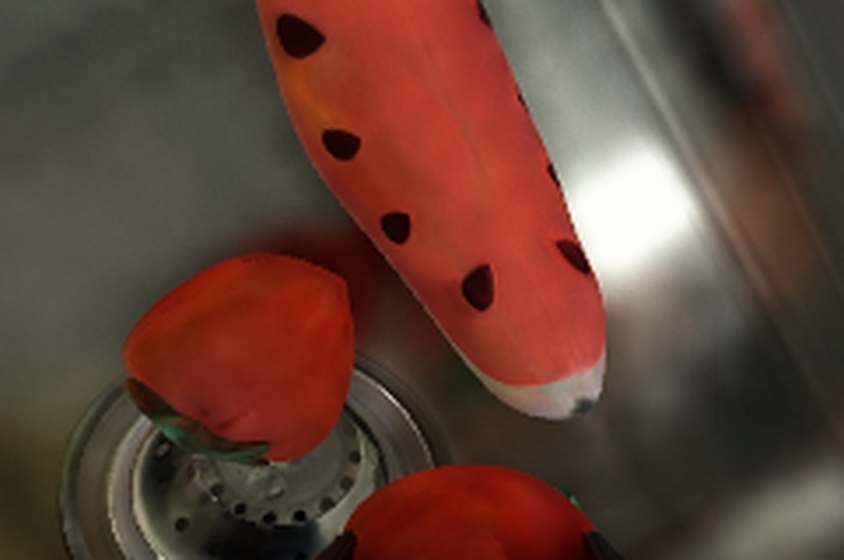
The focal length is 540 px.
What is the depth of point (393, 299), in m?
0.160
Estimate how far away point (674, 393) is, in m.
0.174
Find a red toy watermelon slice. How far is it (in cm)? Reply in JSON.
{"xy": [422, 40], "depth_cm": 10.5}
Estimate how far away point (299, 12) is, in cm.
10.3
